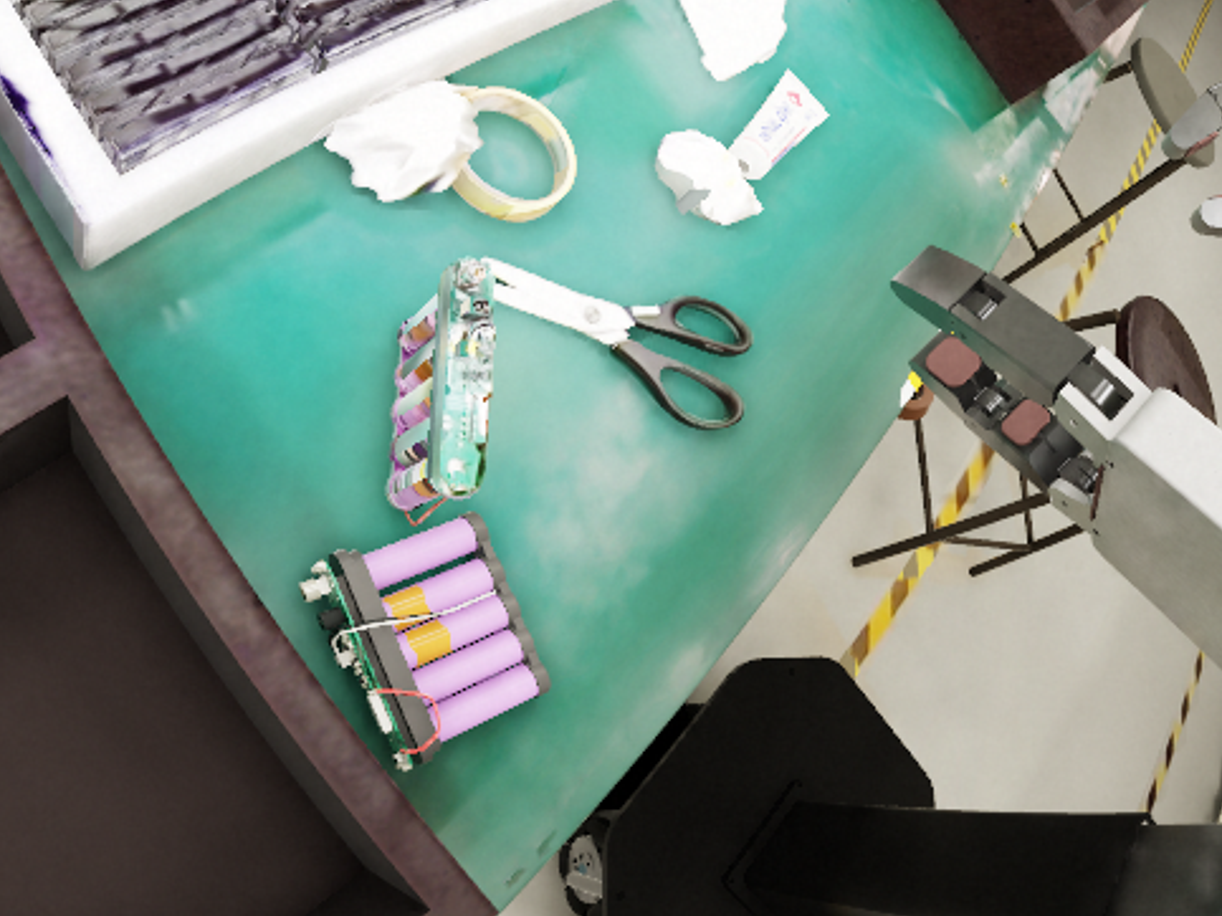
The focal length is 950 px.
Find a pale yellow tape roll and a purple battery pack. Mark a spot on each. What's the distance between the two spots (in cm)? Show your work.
Pale yellow tape roll: at (502, 206), depth ≈ 56.2 cm
Purple battery pack: at (350, 590), depth ≈ 45.0 cm
Difference in the image plane ≈ 21.9 cm
Depth difference = 56.2 - 45.0 = 11.2 cm
Distance = √(difference in the image plane² + depth difference²) = √(21.9² + 11.2²) = 24.6 cm
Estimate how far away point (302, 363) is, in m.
0.495
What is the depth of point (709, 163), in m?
0.634
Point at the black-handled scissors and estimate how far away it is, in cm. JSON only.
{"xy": [588, 317], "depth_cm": 57.1}
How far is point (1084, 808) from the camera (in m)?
1.751
